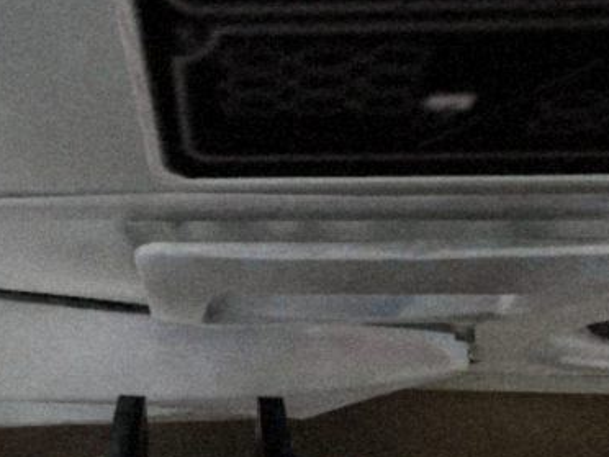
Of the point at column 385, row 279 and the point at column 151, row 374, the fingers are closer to the point at column 385, row 279.
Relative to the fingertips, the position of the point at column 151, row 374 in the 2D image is higher.
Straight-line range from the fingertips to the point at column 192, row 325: 72 mm.
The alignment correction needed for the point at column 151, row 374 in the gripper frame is 22 mm left and 30 mm down.
